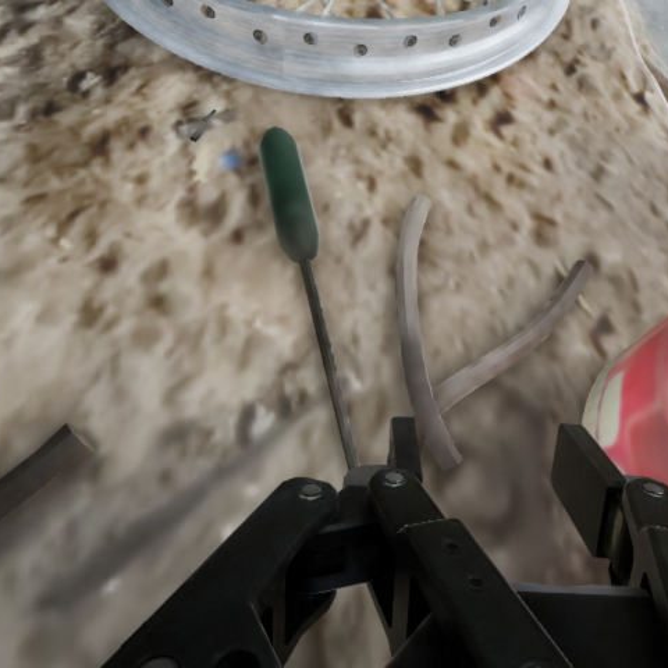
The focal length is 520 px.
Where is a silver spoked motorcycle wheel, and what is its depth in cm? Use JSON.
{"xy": [227, 34], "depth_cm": 35.7}
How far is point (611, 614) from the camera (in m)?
0.08
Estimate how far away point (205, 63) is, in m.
0.36
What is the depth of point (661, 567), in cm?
8.6
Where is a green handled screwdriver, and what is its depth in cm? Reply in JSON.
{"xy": [276, 162], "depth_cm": 31.6}
